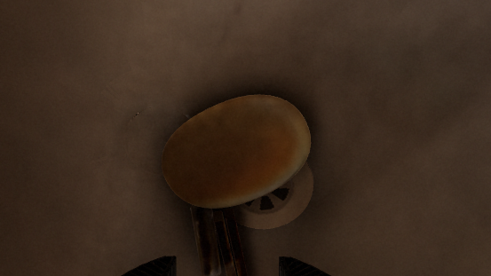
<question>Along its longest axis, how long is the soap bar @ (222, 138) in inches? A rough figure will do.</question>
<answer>3 inches.</answer>
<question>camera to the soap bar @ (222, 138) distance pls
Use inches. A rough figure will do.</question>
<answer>6 inches.</answer>
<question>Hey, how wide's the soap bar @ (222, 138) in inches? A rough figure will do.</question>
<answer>2 inches.</answer>
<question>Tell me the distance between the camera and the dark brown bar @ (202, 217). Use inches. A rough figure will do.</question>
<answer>7 inches.</answer>
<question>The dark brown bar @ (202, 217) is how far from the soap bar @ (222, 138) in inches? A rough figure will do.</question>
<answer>2 inches.</answer>
